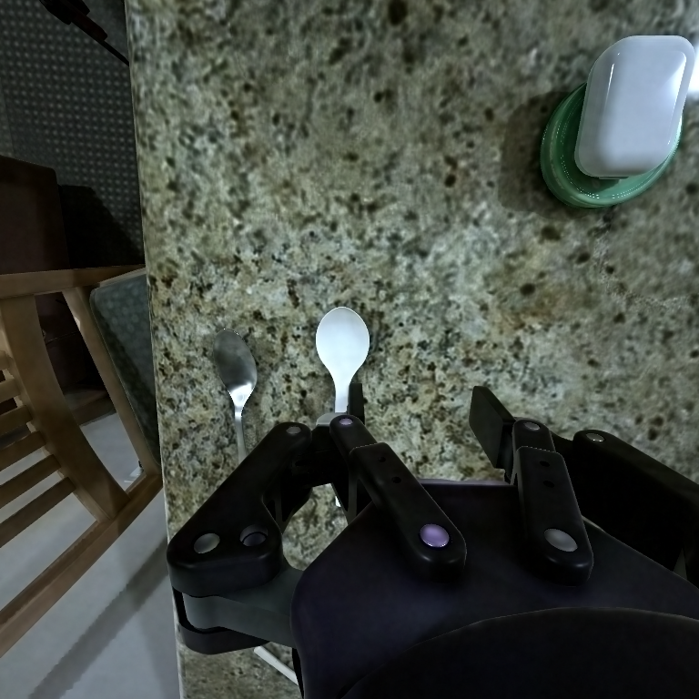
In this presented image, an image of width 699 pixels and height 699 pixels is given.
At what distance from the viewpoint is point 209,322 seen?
0.24m

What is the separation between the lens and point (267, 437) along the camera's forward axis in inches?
4.37

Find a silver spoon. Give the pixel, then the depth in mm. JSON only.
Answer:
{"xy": [240, 362], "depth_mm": 246}

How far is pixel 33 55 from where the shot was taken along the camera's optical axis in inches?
40.41

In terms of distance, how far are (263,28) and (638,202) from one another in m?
0.24

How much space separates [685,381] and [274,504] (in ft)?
0.98

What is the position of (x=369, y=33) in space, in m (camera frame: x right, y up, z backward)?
(0.011, 0.177, -0.188)

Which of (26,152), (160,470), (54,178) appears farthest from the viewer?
(26,152)

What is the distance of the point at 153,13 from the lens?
0.621 ft

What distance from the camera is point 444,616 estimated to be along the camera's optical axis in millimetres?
60

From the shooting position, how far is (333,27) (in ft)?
0.62

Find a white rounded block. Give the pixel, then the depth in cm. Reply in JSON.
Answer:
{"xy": [659, 80], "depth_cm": 15.8}

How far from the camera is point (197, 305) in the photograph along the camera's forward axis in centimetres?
23.7

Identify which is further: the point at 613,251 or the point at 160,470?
the point at 160,470

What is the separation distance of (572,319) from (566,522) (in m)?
0.20

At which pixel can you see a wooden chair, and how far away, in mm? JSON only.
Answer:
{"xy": [115, 349], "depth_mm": 613}

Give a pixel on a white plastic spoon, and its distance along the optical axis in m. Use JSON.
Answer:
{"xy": [336, 335], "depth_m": 0.234}

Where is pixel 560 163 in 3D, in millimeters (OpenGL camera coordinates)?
(118, 105, -188)

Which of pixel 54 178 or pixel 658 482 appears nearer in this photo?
pixel 658 482

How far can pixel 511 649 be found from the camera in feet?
0.11

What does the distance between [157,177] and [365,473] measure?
228 mm
